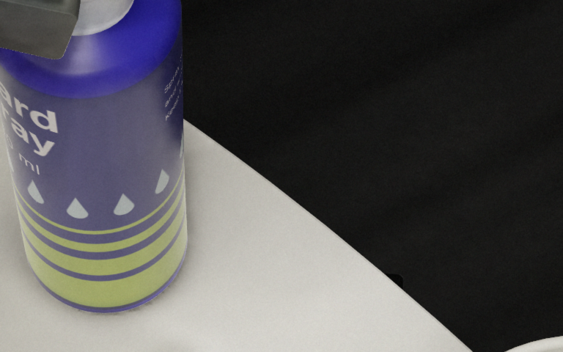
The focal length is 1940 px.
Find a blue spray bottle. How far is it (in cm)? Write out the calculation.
Pixel: (63, 163)
Endpoints: (8, 159), (183, 155)
Size in the image = √((183 − 8)² + (159 − 155)²) = 175 px
Physical size ≈ 4.9 cm
Depth = focal length × physical size / size in the image = 1940 × 4.9 / 175 = 54.3 cm
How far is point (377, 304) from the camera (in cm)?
60.7
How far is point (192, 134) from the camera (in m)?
0.634
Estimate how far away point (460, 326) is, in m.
1.394
